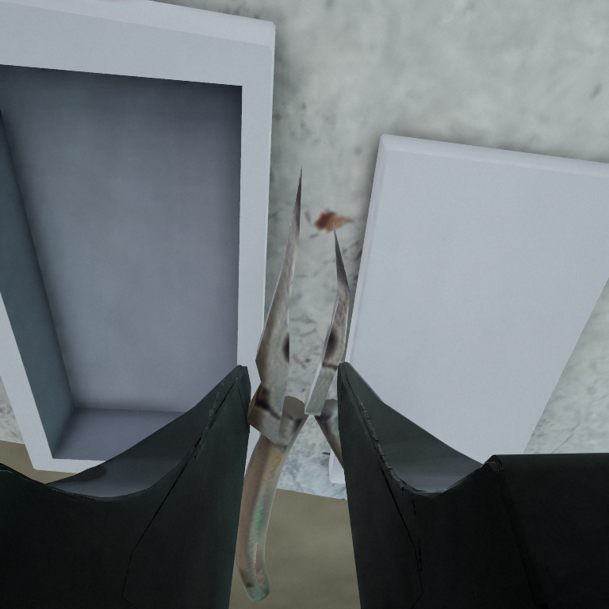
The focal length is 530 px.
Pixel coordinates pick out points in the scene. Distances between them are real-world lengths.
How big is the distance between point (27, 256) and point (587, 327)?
0.227m

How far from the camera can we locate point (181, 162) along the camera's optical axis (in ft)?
0.572

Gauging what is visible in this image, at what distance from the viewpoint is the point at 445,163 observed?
17.0 centimetres

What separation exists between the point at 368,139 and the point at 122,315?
0.118 metres

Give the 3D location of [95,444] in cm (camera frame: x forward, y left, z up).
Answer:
(22.9, 9.1, -6.1)

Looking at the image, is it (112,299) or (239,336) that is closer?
(239,336)

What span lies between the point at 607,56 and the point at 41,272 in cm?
20.7

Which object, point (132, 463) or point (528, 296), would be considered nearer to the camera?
point (132, 463)

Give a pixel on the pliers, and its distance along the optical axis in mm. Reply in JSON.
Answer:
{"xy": [277, 434], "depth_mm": 144}

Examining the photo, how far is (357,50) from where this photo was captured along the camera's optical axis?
0.527 ft

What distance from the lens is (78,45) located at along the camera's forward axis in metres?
0.126

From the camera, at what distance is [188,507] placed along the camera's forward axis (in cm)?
8.4

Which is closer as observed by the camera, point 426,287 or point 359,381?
point 359,381

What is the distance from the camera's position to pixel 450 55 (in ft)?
0.532

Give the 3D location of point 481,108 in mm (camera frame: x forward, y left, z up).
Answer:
(172, -58, 64)

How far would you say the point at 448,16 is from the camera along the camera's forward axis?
155mm

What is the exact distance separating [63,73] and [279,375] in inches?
4.37

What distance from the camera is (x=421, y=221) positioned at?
18.3 cm
